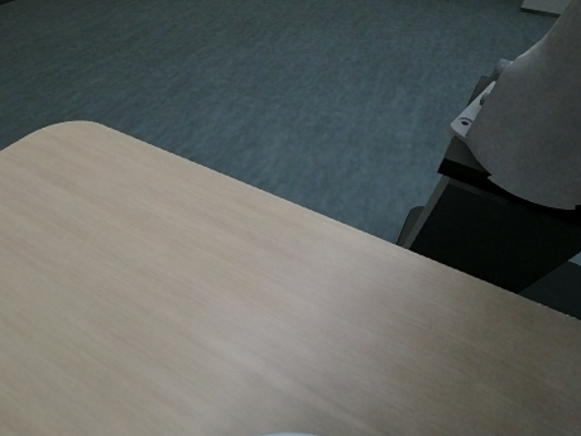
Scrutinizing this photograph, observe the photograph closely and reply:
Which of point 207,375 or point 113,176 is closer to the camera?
point 207,375

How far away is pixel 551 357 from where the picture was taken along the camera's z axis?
0.205 meters

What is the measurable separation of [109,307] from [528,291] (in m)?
1.013

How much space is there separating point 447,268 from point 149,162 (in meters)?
0.315

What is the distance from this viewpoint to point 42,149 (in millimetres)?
343

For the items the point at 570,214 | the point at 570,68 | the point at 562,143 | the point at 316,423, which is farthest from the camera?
the point at 570,214

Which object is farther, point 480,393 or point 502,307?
point 502,307

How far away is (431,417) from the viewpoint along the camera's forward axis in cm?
18.5

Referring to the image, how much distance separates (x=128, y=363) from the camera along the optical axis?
20.8cm

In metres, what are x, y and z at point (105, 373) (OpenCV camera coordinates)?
(-0.124, 0.105, 0.204)

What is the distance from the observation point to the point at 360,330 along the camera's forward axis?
0.219 meters

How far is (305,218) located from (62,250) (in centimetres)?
21.2

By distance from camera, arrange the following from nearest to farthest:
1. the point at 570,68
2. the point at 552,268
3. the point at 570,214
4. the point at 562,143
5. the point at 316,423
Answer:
the point at 316,423 < the point at 570,68 < the point at 562,143 < the point at 570,214 < the point at 552,268

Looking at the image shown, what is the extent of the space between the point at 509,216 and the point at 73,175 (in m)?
0.453

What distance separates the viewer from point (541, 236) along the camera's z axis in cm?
29.6

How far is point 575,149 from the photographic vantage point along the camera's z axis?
0.238m

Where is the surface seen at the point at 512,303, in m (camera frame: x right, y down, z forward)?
(0.177, 0.069, 0.229)

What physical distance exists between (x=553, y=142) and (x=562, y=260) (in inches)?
5.44

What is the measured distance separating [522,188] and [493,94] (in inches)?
3.75

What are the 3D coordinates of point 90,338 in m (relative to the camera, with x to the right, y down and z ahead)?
(-0.143, 0.087, 0.219)

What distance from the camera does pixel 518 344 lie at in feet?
0.692

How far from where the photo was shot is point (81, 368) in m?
0.206
